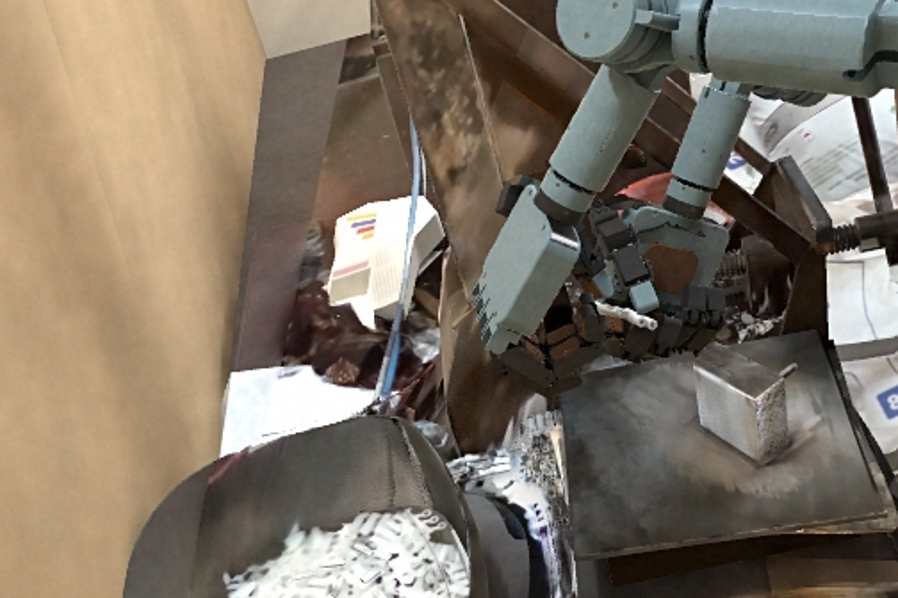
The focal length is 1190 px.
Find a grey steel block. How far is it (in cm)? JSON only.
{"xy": [758, 403], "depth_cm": 122.8}
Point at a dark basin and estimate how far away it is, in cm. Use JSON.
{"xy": [366, 477], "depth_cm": 142.2}
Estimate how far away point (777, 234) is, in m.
1.330
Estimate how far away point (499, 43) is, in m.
1.162
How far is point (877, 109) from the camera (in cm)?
230.8
